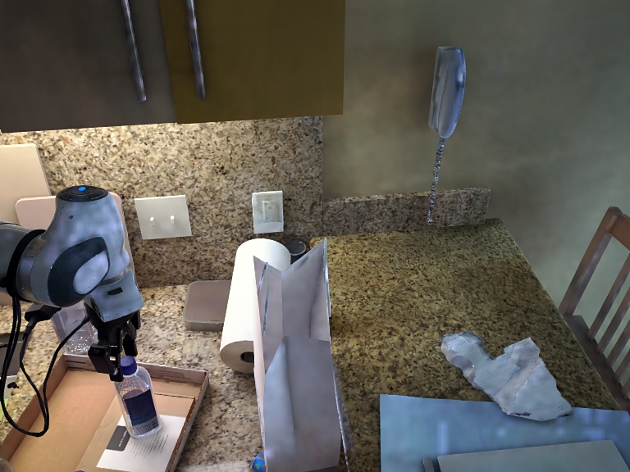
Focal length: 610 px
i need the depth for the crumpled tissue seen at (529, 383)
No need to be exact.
107 cm
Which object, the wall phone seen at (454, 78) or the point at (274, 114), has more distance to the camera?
the wall phone seen at (454, 78)
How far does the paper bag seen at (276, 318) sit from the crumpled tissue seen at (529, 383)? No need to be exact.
46 cm
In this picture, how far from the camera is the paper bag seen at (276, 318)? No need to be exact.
107 cm
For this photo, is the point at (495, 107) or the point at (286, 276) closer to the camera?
the point at (286, 276)
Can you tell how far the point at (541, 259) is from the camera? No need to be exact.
168 cm
